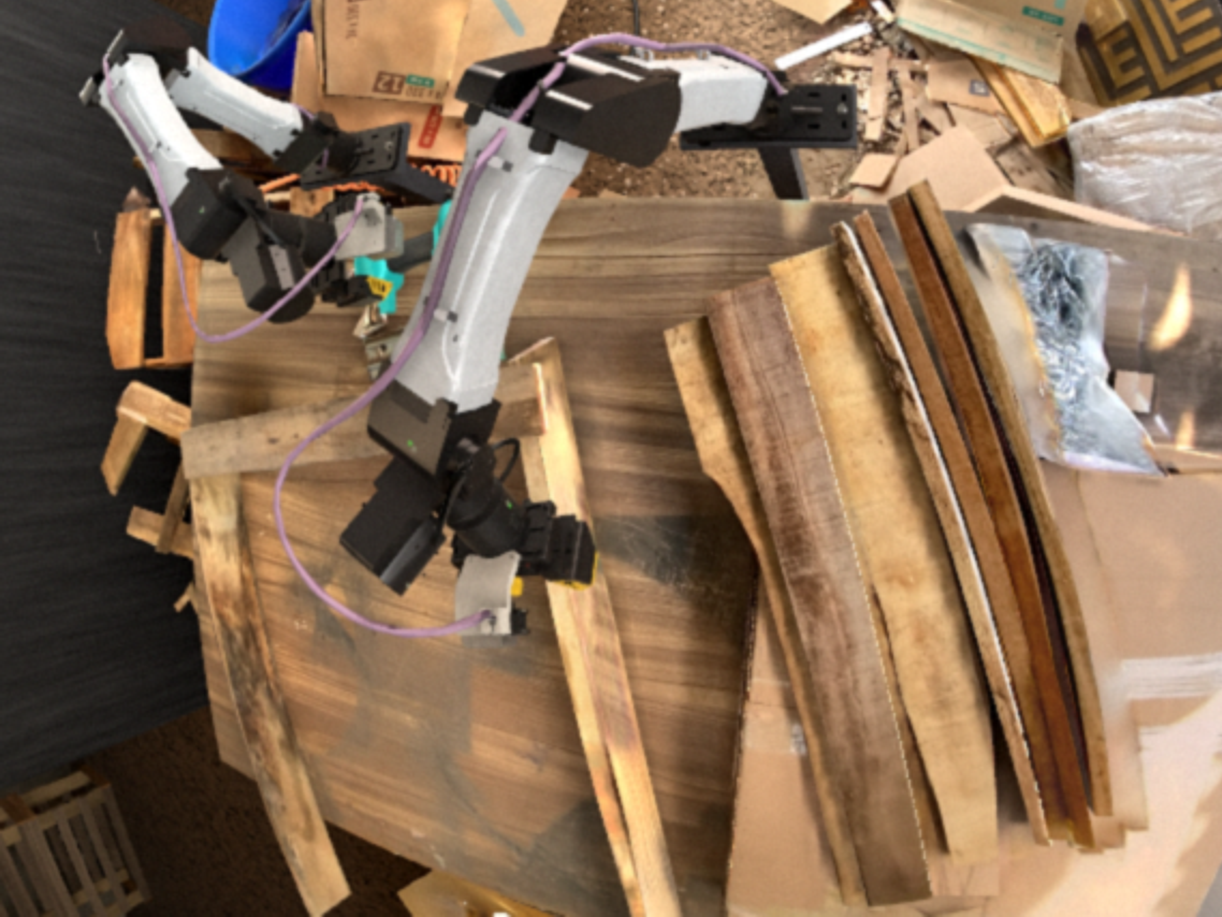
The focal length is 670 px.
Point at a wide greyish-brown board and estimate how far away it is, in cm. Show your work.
Location: (860, 714)
Endpoints: (792, 603), (862, 584)
Apparent size = √((862 - 792)² + (603 - 584)²) = 73 px
Actual size ≈ 6.7 cm
Distance = focal length × actual size / apparent size = 670 × 6.7 / 73 = 61.5 cm
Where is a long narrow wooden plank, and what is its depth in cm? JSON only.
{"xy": [205, 469], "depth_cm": 82.8}
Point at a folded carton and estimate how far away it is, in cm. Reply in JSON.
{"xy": [402, 39], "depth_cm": 136.4}
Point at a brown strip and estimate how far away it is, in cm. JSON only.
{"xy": [958, 467], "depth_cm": 55.7}
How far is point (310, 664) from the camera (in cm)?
91.7
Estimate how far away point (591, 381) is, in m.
0.792
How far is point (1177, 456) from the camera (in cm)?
59.6
